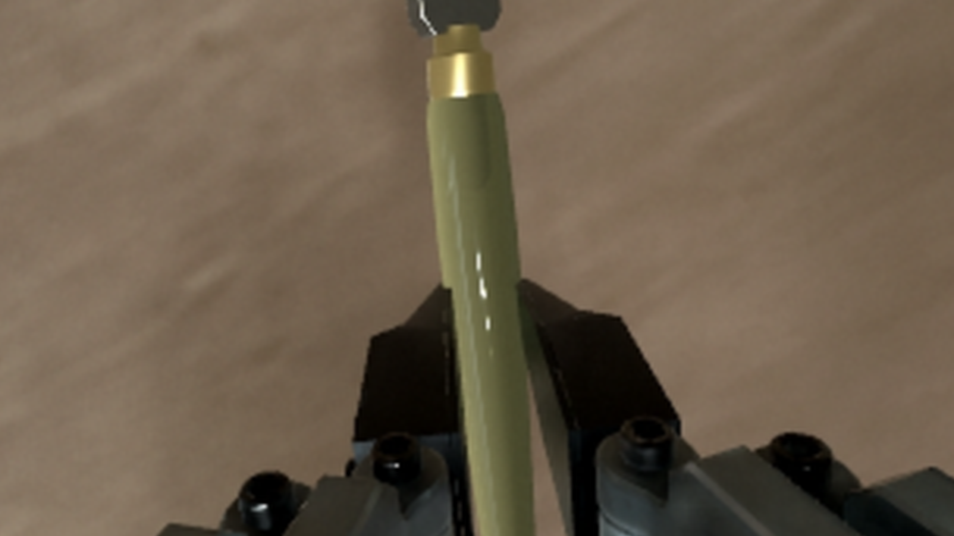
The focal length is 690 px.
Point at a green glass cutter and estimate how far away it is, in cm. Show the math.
Location: (472, 261)
Endpoints: (439, 260), (517, 253)
Apparent size = sqrt((517 - 439)^2 + (260 - 253)^2) = 78 px
True size: about 1.4 cm
Distance from the camera = focal length * true size / apparent size = 690 * 1.4 / 78 = 12.4 cm
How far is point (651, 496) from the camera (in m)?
0.06
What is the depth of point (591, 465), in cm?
7.8
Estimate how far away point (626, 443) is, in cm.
6.7
